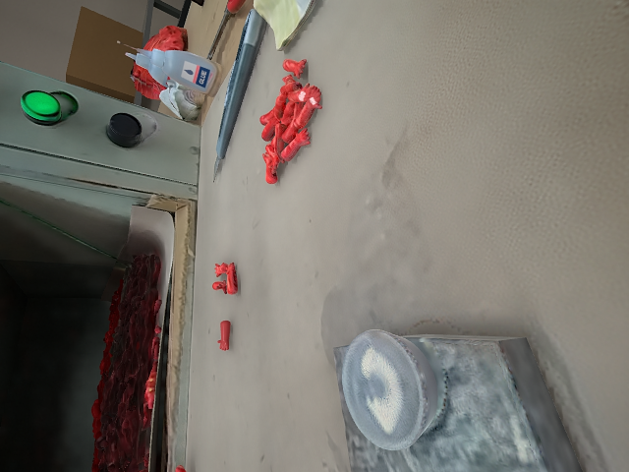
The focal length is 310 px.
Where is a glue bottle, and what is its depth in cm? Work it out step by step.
Position in the image: (207, 74)
Opposite edges: (185, 86), (198, 55)
Size in the image = sqrt((198 - 185)**2 + (86 - 55)**2) = 34 px
Real size ~ 3.4 cm
Distance = focal length * real size / size in the image = 310 * 3.4 / 34 = 31.0 cm
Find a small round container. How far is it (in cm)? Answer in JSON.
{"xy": [386, 399], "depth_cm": 7.9}
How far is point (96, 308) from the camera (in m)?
0.87
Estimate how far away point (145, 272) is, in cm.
44.2
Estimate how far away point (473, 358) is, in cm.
7.1
